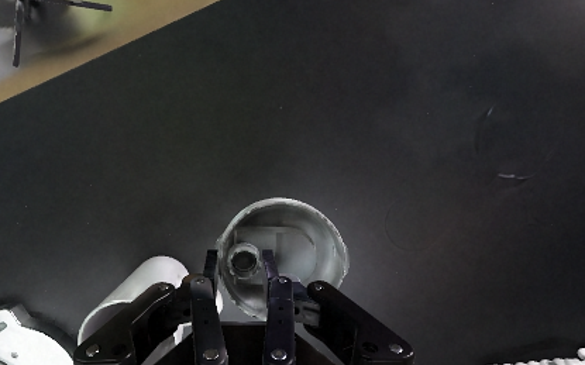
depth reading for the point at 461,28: 38.6 cm
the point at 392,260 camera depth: 39.9 cm
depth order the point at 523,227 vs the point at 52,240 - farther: the point at 523,227
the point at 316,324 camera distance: 16.4 cm
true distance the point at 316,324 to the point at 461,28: 36.1 cm
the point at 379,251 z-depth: 39.5 cm
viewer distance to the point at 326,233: 22.6 cm
